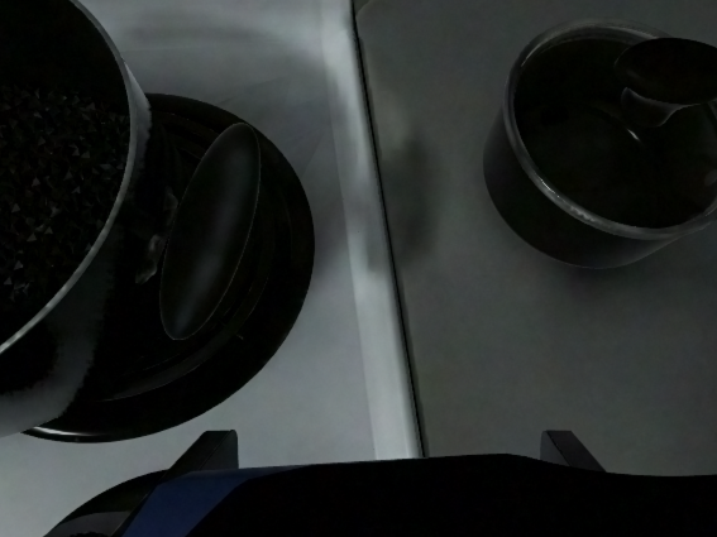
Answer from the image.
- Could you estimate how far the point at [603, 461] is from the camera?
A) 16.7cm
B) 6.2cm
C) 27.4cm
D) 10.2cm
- C
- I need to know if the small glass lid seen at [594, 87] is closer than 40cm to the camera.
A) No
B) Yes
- B
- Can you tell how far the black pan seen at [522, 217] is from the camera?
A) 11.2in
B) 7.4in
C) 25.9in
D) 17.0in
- A
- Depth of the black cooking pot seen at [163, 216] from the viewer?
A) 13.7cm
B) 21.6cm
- B
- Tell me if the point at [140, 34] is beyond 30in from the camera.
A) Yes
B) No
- B
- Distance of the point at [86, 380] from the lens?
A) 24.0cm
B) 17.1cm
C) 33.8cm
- A
